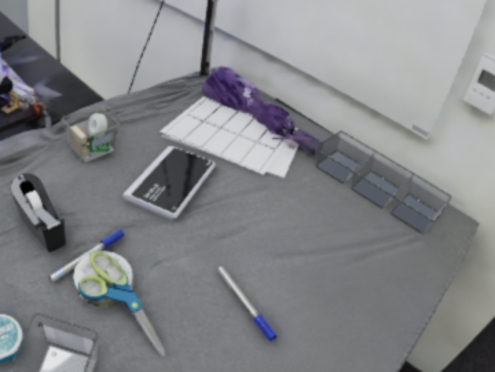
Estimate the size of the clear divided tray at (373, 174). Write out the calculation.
Actual size ≈ 33.8 cm
Edge pixels: (320, 144), (439, 216)
Size in pixels = √((439 - 320)² + (216 - 144)²) = 139 px
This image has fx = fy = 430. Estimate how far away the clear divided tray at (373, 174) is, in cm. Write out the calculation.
Distance from the camera = focal length × actual size / size in pixels = 430 × 33.8 / 139 = 104.6 cm
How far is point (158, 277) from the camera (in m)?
0.70
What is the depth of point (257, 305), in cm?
69.9
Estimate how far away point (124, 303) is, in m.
0.64
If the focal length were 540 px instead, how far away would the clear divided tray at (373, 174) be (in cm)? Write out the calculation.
Distance from the camera = focal length × actual size / size in pixels = 540 × 33.8 / 139 = 131.3 cm
